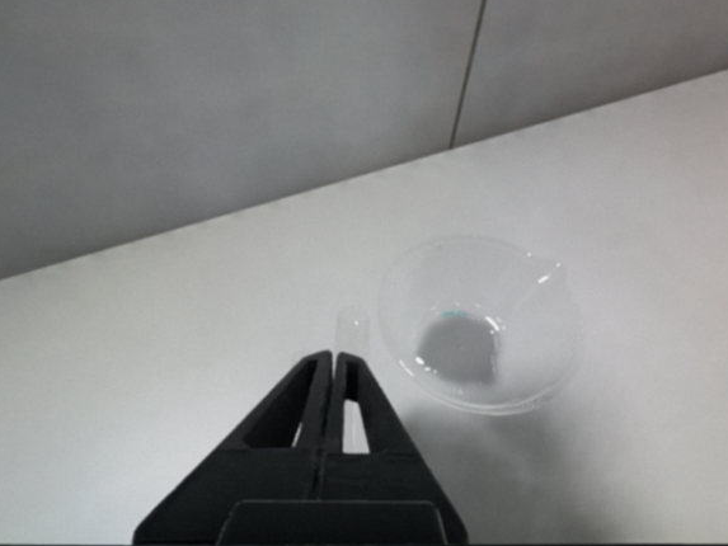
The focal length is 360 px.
The estimated depth of the clear glass container at [458, 338] from the camera is 0.191 meters.
Relative to the camera, the spot at pixel [661, 149] sits at a depth of 0.287 meters.
The photo places the spot at pixel [263, 114] at a depth of 0.212 meters.
The distance from the spot at pixel [202, 79] to the spot at pixel [26, 513] is 0.211 meters.
The range from the camera to the spot at pixel [202, 79] is 0.184 meters.
The spot at pixel [26, 513] sits 0.149 meters from the camera.
The clear glass container at [458, 338] and the spot at pixel [364, 170] are 0.151 meters apart.
Of the spot at pixel [97, 38] and the spot at pixel [364, 170], the one farther from the camera is the spot at pixel [364, 170].
